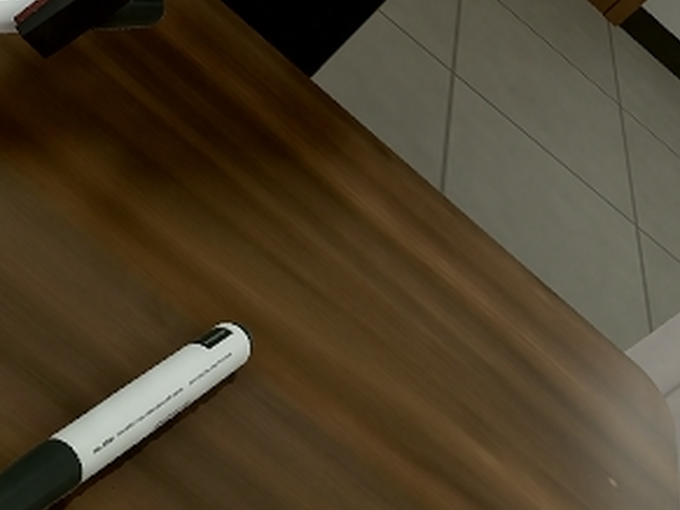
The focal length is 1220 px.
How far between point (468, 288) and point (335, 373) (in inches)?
5.38

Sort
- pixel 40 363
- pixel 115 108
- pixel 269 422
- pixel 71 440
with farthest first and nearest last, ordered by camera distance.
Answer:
pixel 115 108, pixel 269 422, pixel 40 363, pixel 71 440

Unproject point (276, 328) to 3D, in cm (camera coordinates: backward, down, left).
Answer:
(-47.7, 2.9, 2.5)

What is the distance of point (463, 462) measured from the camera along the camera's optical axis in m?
0.510

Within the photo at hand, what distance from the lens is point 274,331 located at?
47.6 cm

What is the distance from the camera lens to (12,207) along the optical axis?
0.415 meters

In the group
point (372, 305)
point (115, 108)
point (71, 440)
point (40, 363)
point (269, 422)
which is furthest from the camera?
point (372, 305)

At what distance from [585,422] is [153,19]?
11.72 inches

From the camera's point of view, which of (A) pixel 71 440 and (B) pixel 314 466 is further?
(B) pixel 314 466

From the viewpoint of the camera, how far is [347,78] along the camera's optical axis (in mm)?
2429

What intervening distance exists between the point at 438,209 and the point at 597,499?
0.536 ft

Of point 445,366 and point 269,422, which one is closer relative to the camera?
point 269,422

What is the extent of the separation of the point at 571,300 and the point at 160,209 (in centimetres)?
210.3

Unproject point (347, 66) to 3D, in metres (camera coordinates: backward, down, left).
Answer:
(-2.461, -0.380, -0.014)

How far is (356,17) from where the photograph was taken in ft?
2.737

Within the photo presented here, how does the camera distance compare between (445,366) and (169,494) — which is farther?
(445,366)

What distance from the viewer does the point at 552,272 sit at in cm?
252.5

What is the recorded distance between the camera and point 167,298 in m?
0.443

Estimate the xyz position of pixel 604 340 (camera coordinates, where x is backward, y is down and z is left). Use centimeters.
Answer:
(-67.1, 4.6, -14.1)

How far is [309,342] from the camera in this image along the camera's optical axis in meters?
0.487

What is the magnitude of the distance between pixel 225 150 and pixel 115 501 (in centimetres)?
20.2

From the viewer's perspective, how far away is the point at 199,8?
59.1 cm
